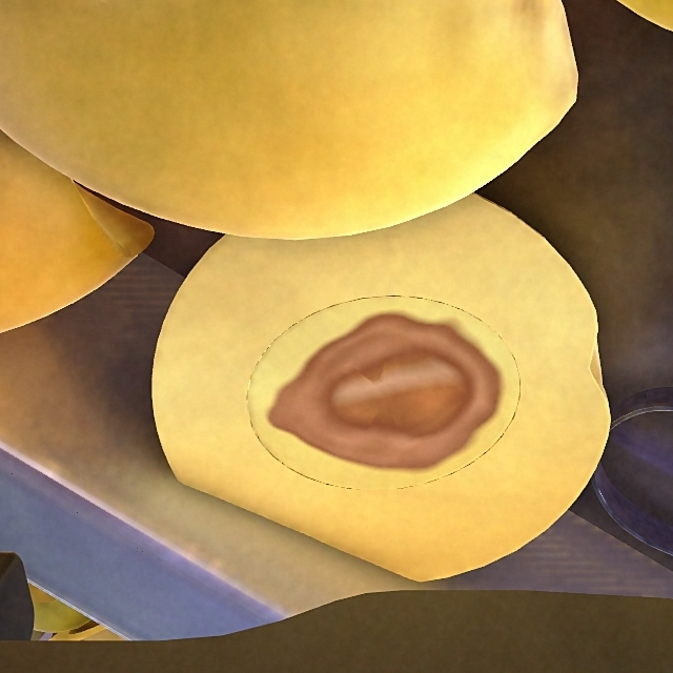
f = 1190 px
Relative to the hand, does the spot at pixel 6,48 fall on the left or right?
left
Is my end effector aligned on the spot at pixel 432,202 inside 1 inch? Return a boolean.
false
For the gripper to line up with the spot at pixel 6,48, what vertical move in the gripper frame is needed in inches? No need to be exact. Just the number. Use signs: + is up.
2
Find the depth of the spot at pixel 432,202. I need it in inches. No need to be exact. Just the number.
5
